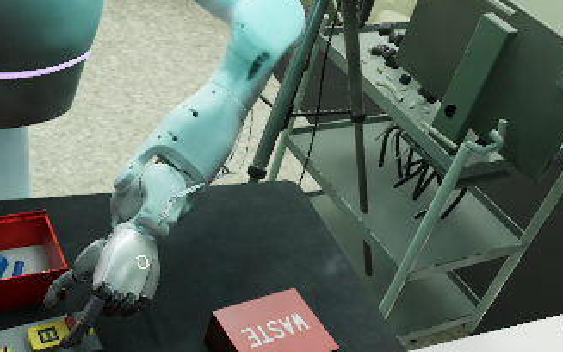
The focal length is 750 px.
- Estimate depth: pixel [102, 206].
- Somewhere near 1331 mm.
- Looking at this photo, is pixel [76, 251] or pixel [152, 287] farther from where the picture was taken?
- Pixel [76, 251] is farther.
- What's the depth of pixel [11, 233] in this frame?
- Around 1164 mm.
- Checking: how far is pixel [138, 190] from pixel [152, 287]?
- Looks like 137 mm.
- What's the 3D distance pixel [42, 104] to pixel [76, 251]?
- Straight line: 253 mm.
